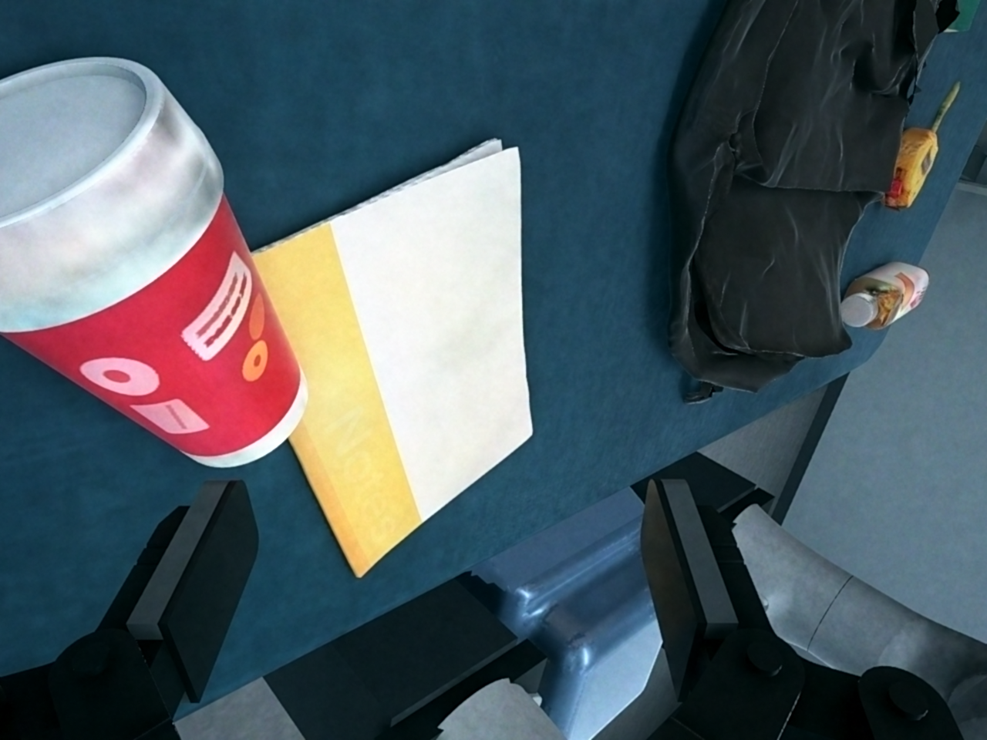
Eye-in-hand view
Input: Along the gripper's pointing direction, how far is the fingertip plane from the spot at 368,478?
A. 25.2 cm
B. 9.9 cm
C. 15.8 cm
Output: C
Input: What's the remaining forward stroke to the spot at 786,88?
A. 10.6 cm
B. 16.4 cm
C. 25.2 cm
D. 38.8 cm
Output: D
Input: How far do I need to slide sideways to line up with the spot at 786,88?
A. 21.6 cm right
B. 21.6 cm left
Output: A
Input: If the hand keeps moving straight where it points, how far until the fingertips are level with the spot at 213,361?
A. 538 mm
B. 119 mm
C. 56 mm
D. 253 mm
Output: C
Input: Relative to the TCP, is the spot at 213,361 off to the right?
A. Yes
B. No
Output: B
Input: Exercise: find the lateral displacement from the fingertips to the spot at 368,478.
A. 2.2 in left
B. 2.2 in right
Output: A
